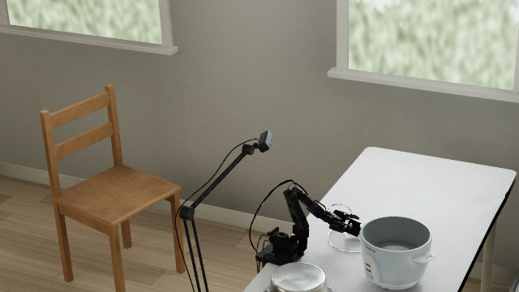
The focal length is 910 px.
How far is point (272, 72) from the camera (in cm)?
418.4
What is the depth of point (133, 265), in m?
4.336
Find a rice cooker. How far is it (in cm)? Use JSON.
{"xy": [405, 260], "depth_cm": 269.5}
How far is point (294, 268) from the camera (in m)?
2.752
